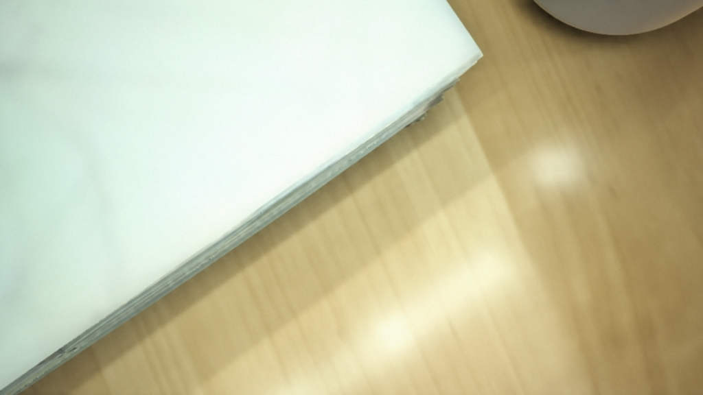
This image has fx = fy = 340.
### What's the depth to the spot at (351, 304)?
4.0 inches.

### How far does the camera sit from the spot at (567, 292)?
4.0 inches.

### Please determine how far apart the spot at (465, 196) and the spot at (246, 9) are.
3.0 inches.

### From this vantage point, how far off is the spot at (465, 196)?
4.0 inches.

